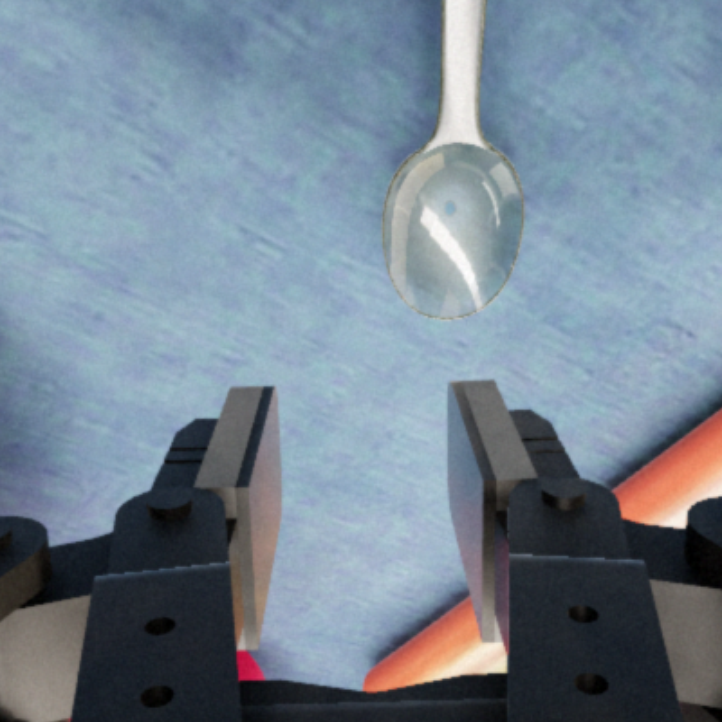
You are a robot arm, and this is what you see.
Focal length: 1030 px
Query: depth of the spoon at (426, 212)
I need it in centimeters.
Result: The camera is 21.4 cm from the spoon at (426, 212).
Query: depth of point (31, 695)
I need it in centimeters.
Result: The camera is 11.0 cm from point (31, 695).
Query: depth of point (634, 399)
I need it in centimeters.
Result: The camera is 25.5 cm from point (634, 399).
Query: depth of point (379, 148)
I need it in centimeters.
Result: The camera is 20.5 cm from point (379, 148).
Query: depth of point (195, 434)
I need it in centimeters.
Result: The camera is 14.8 cm from point (195, 434).
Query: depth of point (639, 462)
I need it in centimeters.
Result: The camera is 27.1 cm from point (639, 462).
